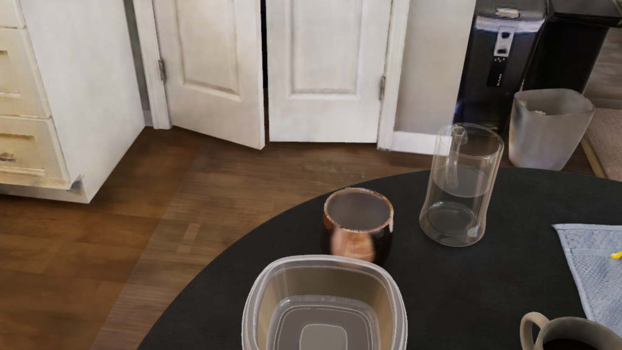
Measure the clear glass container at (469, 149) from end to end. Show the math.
Real size ≈ 17.2 cm
Edges: (446, 245), (474, 124)
Size in the image = √((474 - 446)² + (245 - 124)²) = 124 px
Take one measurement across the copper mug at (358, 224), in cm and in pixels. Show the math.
Real size ≈ 9.0 cm
Edges: (322, 216), (393, 232)
Size in the image = √((393 - 322)² + (232 - 216)²) = 73 px
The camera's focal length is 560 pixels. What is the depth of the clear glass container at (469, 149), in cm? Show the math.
Depth = focal length × real size / size in the image = 560 × 17.2 / 124 = 77.7 cm
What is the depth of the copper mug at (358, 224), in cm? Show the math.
Depth = focal length × real size / size in the image = 560 × 9.0 / 73 = 69.0 cm
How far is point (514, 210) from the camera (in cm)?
85.2
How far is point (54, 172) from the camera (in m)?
1.828
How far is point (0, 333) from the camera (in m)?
1.541
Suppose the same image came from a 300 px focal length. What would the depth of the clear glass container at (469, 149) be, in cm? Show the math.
Depth = focal length × real size / size in the image = 300 × 17.2 / 124 = 41.6 cm
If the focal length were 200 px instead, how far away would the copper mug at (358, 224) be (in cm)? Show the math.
Depth = focal length × real size / size in the image = 200 × 9.0 / 73 = 24.7 cm
